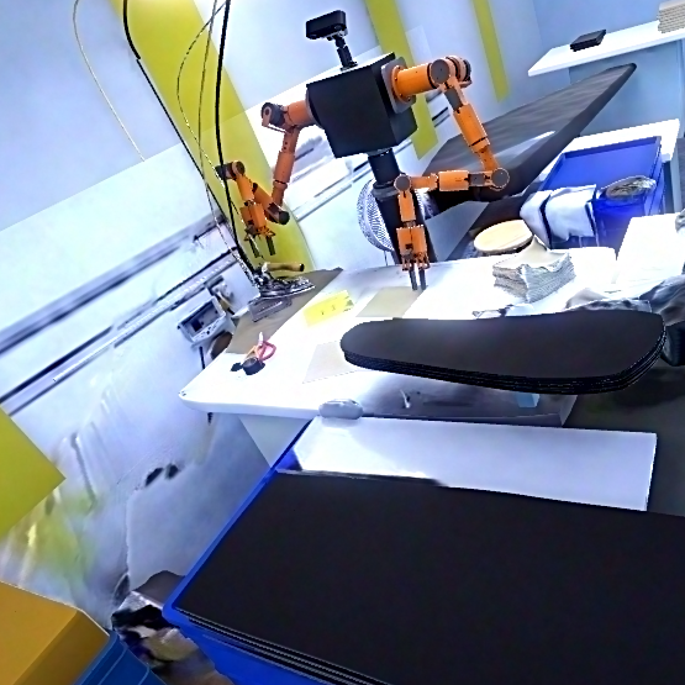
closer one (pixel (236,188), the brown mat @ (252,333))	the brown mat @ (252,333)
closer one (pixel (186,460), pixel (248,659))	pixel (248,659)
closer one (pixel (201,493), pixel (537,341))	pixel (537,341)
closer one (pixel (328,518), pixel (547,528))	pixel (547,528)
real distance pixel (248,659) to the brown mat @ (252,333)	1.20 metres
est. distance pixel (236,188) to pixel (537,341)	1.76 metres
